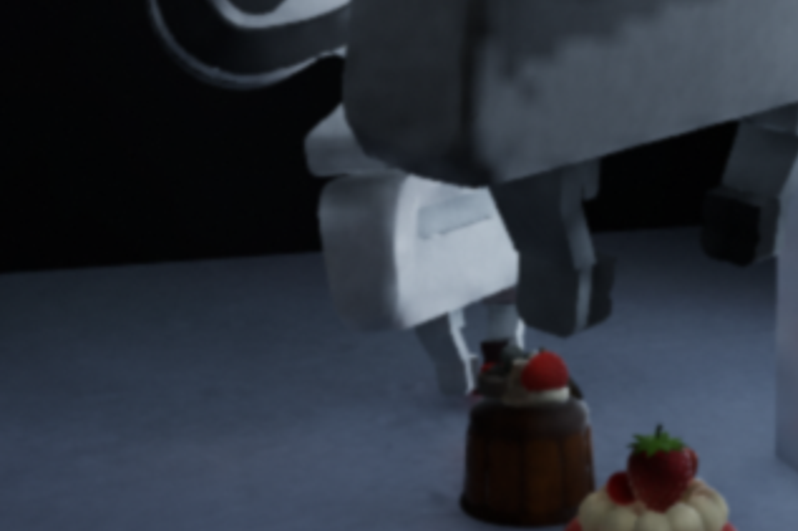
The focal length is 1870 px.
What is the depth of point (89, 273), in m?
1.292
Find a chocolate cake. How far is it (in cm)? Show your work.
Position in the image: (512, 421)
Edges: (524, 528), (543, 347)
Apparent size = sqrt((543 - 524)^2 + (528 - 347)^2) = 182 px
Actual size ≈ 7.6 cm
Distance from the camera = focal length * actual size / apparent size = 1870 * 7.6 / 182 = 78.1 cm
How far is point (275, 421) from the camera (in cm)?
93.4
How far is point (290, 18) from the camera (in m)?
0.888
